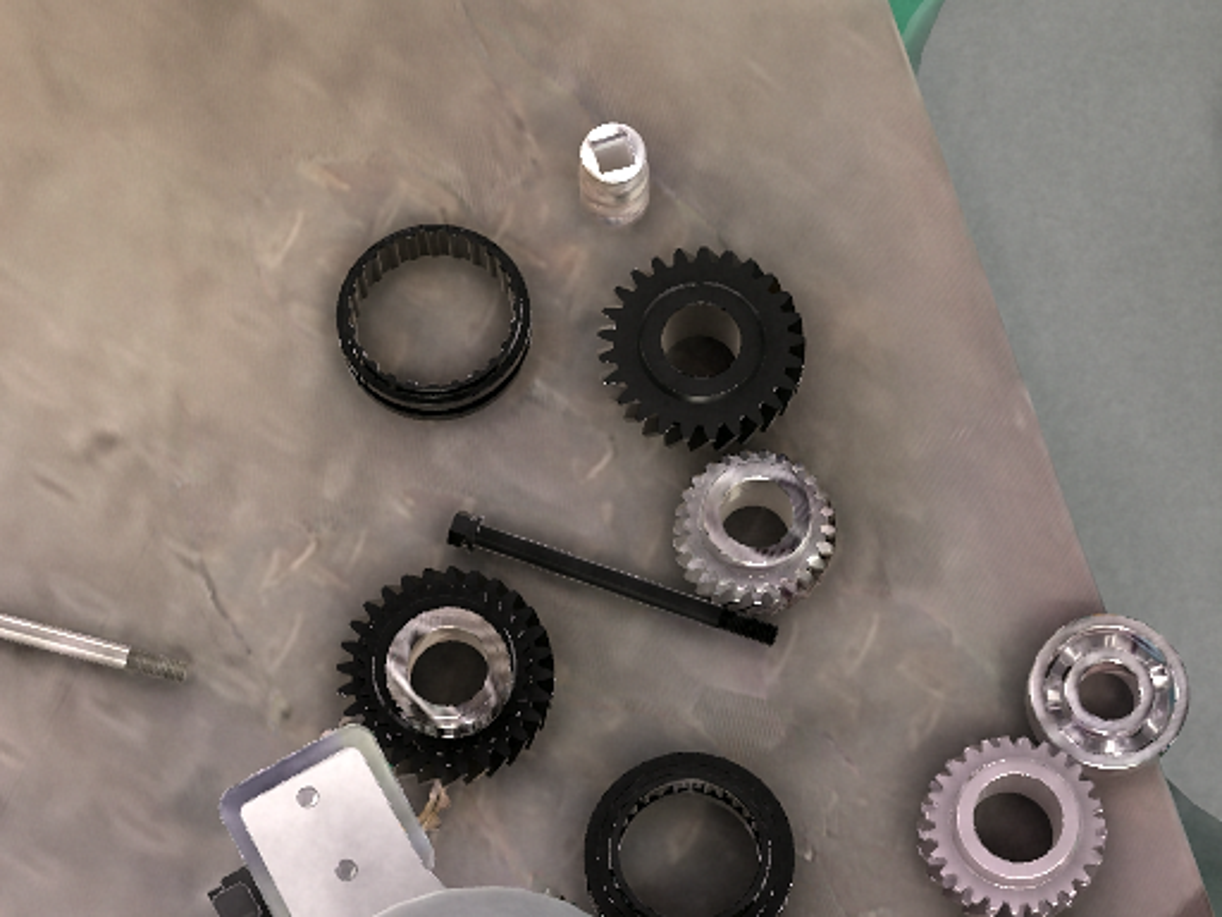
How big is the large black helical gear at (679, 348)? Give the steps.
True size ≈ 6.9 cm
Endpoints: (599, 348), (804, 348)
Size in the image = 804 - 599 = 205 px
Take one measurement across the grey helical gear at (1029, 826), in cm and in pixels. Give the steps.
True size ≈ 5.9 cm
Endpoints: (919, 826), (1105, 826)
Size in the image = 1105 - 919 = 186 px
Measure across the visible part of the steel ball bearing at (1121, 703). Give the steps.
True size ≈ 5.2 cm
Endpoints: (1043, 646), (1174, 742)
Size in the image = sqrt((1174 - 1043)^2 + (742 - 646)^2) = 162 px
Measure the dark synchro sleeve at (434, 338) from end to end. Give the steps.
True size ≈ 6.7 cm
Endpoints: (434, 224), (434, 419)
Size in the image = 419 - 224 = 195 px
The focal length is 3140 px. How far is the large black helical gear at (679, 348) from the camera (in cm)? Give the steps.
Distance from the camera = focal length * true size / size in the image = 3140 * 6.9 / 205 = 105.7 cm
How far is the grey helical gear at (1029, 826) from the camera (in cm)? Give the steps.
Distance from the camera = focal length * true size / size in the image = 3140 * 5.9 / 186 = 99.6 cm
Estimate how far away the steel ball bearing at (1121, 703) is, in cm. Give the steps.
Distance from the camera = focal length * true size / size in the image = 3140 * 5.2 / 162 = 100.8 cm
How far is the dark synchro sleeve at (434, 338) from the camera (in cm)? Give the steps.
Distance from the camera = focal length * true size / size in the image = 3140 * 6.7 / 195 = 107.9 cm
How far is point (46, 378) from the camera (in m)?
1.08
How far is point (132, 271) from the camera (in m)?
1.09
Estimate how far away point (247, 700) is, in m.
1.04
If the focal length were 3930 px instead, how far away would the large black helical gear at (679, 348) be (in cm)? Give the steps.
Distance from the camera = focal length * true size / size in the image = 3930 * 6.9 / 205 = 132.3 cm
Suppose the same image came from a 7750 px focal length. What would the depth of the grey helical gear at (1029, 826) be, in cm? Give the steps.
Distance from the camera = focal length * true size / size in the image = 7750 * 5.9 / 186 = 245.8 cm
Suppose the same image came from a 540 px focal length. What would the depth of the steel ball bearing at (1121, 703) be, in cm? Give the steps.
Distance from the camera = focal length * true size / size in the image = 540 * 5.2 / 162 = 17.3 cm
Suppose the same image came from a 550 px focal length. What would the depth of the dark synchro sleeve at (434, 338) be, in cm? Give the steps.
Distance from the camera = focal length * true size / size in the image = 550 * 6.7 / 195 = 18.9 cm
